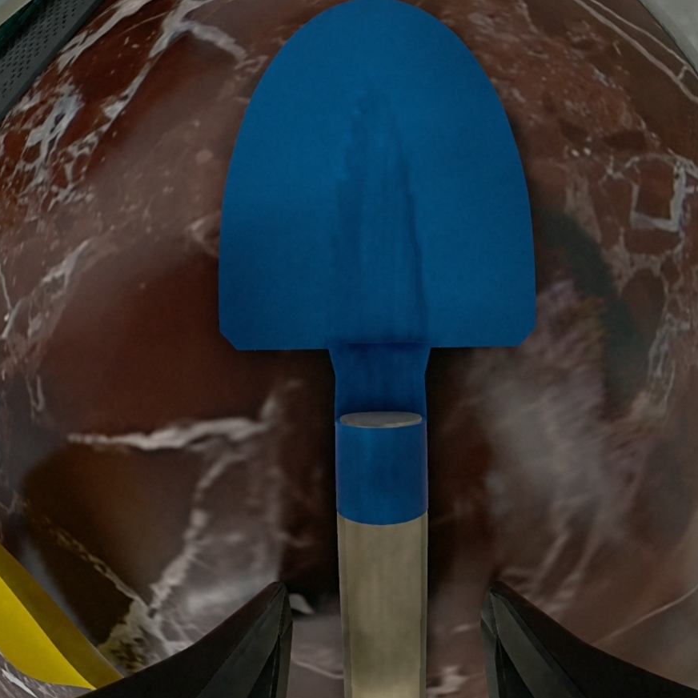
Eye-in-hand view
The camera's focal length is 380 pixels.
What is the full left/right, up/down, forward/back move of the jaws toward the blue trowel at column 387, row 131 in mm? Just the number. Use signs: + is right and up and forward.
[0, 106, 15]
Sideways and up-down adjustment to point the claw at the spot at column 427, row 140 in mm? Just the number. Positive means right and up.
[8, 103]
How far is it from the fingertips to the spot at column 395, row 26 in mm? Just the number.
139
Determine the axial distance between the fingertips and the spot at column 427, row 140. Use mm. Just the number.
13
